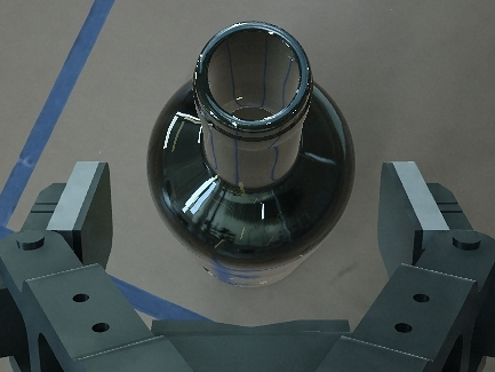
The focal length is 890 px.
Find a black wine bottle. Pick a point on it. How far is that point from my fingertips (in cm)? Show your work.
Where the fingertips would meet: at (245, 202), depth ≈ 20.4 cm
Black wine bottle: at (269, 155), depth ≈ 23.0 cm
Forward = object depth - fingertip depth = 23.0 - 20.4 = 2.6 cm
Right of the fingertips ≈ 0.7 cm
Down from the fingertips ≈ -1.1 cm
Straight-line distance = sqrt(forward^2 + right^2 + down^2) = sqrt(2.6^2 + 0.7^2 + (-1.1)^2) = 2.9 cm
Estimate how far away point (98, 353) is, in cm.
12.0
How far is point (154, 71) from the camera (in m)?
0.468
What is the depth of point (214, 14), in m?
0.474
